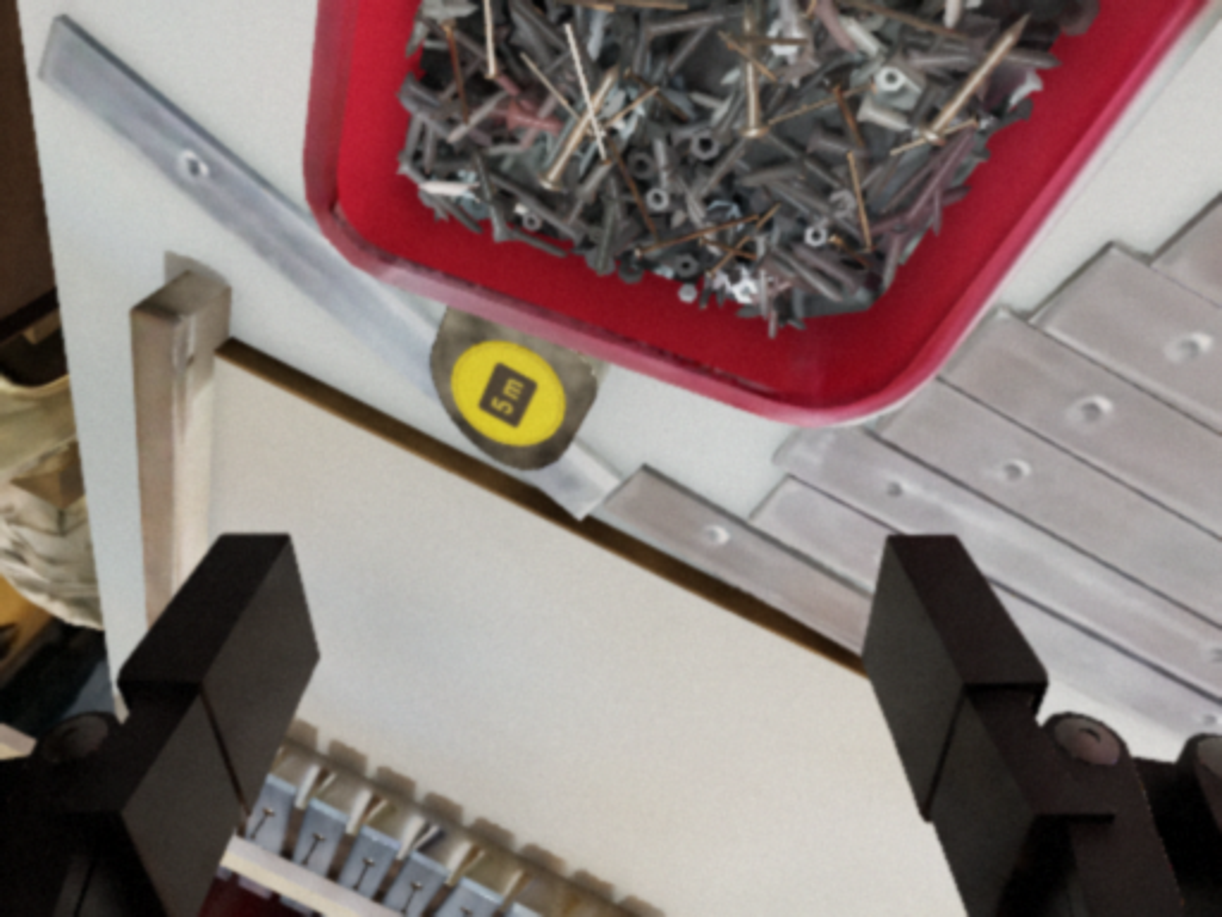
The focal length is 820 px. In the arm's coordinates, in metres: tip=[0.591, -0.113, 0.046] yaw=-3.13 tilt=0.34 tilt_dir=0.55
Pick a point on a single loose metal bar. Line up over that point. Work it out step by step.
Single loose metal bar: pixel (187, 146)
Where the gripper would land: (778, 147)
Error right in the picture ≈ -0.212 m
Error up in the picture ≈ -0.036 m
Picture right, in the arm's axes = (cos(yaw), sin(yaw)) = (cos(-3.13), sin(-3.13)) = (-1.000, -0.012)
Picture up, in the arm's axes = (-sin(yaw), cos(yaw)) = (0.012, -1.000)
Move = error right × picture right + error up × picture up = -0.212 × (-1.000, -0.012) + (-0.036) × (0.012, -1.000) = (0.212, 0.039) m
Goal = tip + move = (0.591, -0.113) + (0.212, 0.039) = (0.803, -0.074) m
Distance to move = √(0.212² + 0.039²) = 0.216 m
Already lined up (within 0.02 m)? 0.216 ≥ 0.02, so no
